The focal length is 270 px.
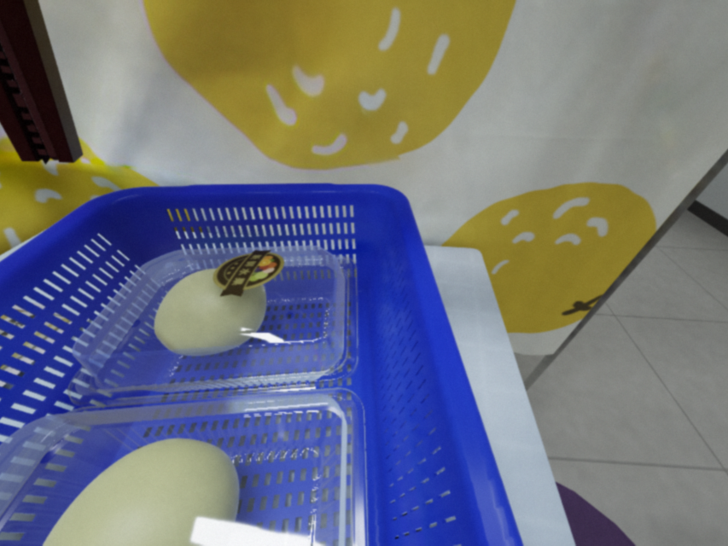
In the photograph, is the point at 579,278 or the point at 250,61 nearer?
the point at 250,61

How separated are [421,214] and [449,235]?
54 mm

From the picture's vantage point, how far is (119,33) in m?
0.253

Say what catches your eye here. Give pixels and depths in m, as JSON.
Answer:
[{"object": "clear plastic fruit container", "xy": [313, 293], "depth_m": 0.204}, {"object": "blue plastic basket", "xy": [412, 376], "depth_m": 0.149}]

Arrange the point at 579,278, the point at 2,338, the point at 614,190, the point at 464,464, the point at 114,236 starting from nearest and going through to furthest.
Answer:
the point at 464,464
the point at 2,338
the point at 114,236
the point at 614,190
the point at 579,278

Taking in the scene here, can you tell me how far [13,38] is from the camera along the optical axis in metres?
0.103

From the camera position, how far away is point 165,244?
0.278m

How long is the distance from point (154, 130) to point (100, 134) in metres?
0.065

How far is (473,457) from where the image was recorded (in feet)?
0.313

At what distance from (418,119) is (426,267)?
0.184m

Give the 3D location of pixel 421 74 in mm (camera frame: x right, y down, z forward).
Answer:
(57, -184, 245)

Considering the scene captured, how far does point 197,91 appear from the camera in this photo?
0.278m

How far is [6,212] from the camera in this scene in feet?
1.284

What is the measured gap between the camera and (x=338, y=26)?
0.230 metres

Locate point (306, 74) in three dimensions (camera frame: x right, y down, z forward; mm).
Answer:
(-48, -182, 255)

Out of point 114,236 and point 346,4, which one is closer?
point 346,4

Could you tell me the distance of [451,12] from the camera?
0.708ft

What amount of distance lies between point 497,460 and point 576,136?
0.322 meters
